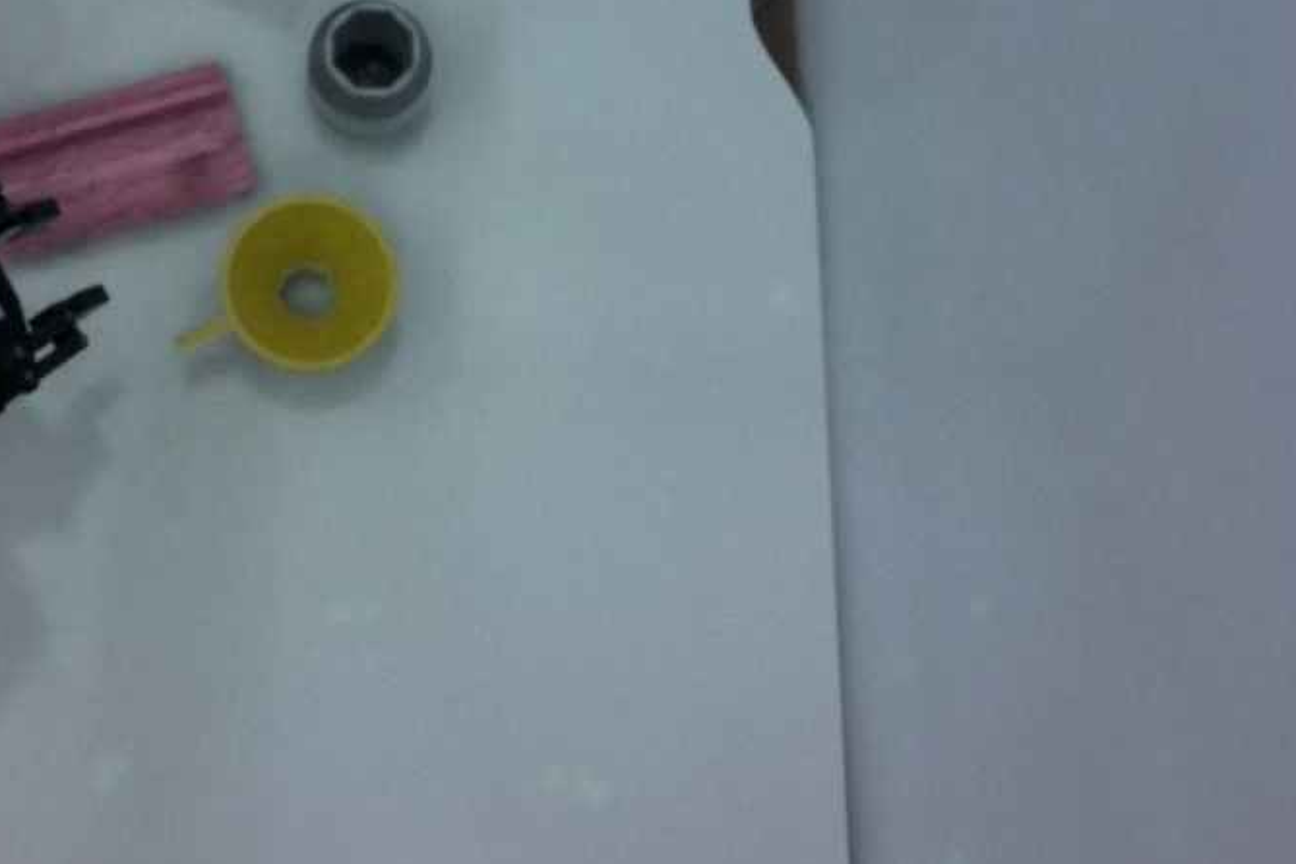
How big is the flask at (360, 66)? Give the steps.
Actual span ≈ 5.2 cm
Endpoints: (308, 49), (425, 88)
Span in pixels = √((425 − 308)² + (88 − 49)²) = 123 px
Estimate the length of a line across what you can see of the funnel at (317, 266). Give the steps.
Actual span ≈ 7.4 cm
Endpoints: (265, 359), (352, 204)
Span in pixels = √((352 − 265)² + (359 − 204)²) = 178 px
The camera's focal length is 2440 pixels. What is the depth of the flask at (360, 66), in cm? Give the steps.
Distance = focal length × actual span ÷ span in pixels = 2440 × 5.2 ÷ 123 = 103.2 cm
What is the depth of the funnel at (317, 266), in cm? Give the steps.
Distance = focal length × actual span ÷ span in pixels = 2440 × 7.4 ÷ 178 = 101.4 cm
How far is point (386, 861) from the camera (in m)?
1.013
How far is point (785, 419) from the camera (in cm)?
104.8
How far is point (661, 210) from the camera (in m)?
1.061
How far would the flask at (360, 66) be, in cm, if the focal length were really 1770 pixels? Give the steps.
Distance = focal length × actual span ÷ span in pixels = 1770 × 5.2 ÷ 123 = 74.8 cm
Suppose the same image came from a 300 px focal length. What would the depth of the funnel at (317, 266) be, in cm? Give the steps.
Distance = focal length × actual span ÷ span in pixels = 300 × 7.4 ÷ 178 = 12.5 cm
